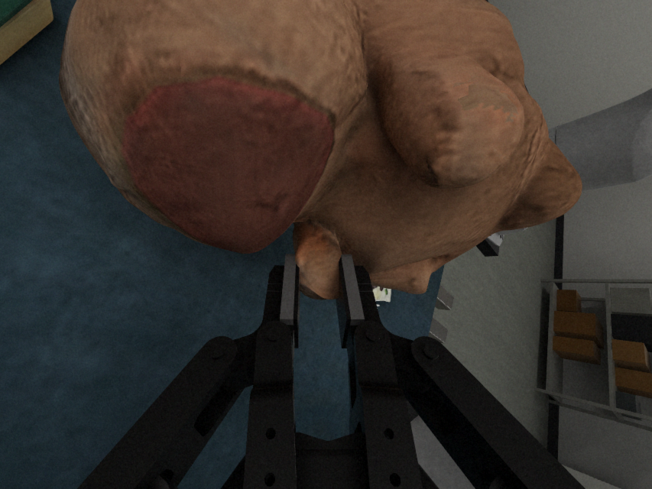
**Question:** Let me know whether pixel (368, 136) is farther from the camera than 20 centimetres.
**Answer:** No

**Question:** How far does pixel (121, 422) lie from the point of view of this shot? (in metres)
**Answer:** Its depth is about 0.192 metres.

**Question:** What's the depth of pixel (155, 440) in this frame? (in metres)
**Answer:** 0.070 metres from the camera.

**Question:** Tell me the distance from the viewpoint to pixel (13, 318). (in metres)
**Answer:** The depth is 0.161 metres.

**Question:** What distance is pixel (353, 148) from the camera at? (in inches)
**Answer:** 4.1 inches.

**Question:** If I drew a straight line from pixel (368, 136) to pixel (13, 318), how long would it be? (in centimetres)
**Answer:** 24.0 centimetres or so.

